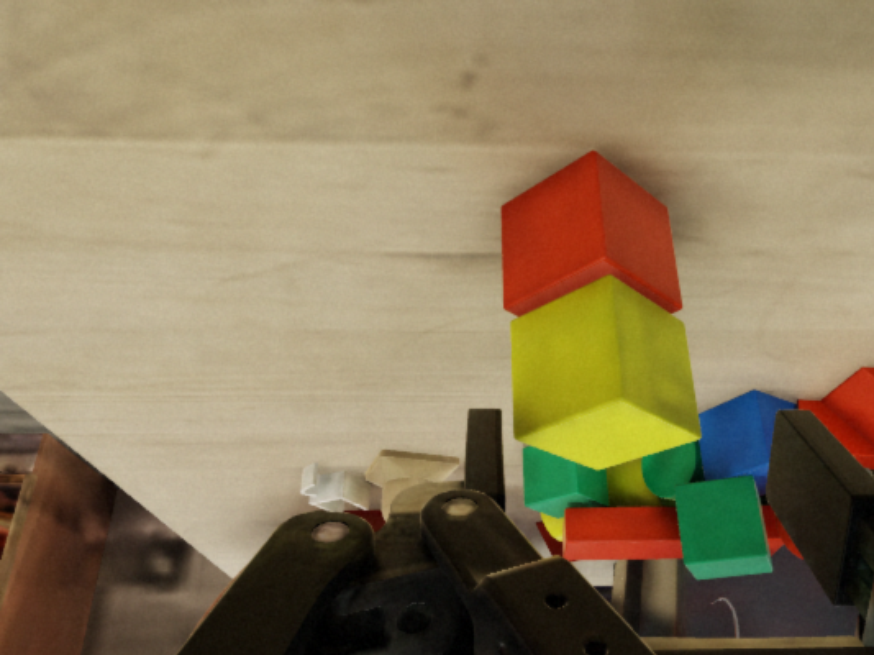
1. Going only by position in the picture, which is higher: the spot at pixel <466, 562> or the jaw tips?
the jaw tips
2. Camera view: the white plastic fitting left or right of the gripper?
left
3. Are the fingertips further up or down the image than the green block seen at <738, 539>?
up
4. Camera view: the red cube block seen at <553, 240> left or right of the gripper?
left
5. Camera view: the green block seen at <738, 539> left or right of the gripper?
right
